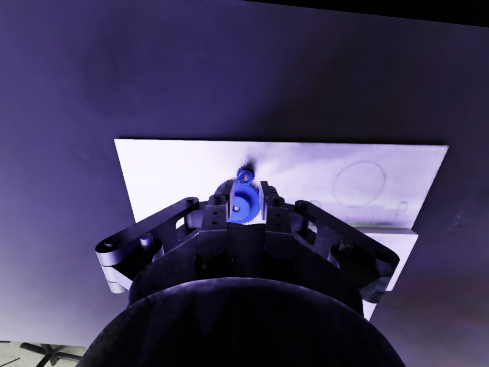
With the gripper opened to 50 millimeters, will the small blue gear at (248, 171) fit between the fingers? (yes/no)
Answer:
Yes
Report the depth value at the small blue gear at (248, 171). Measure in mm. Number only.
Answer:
183
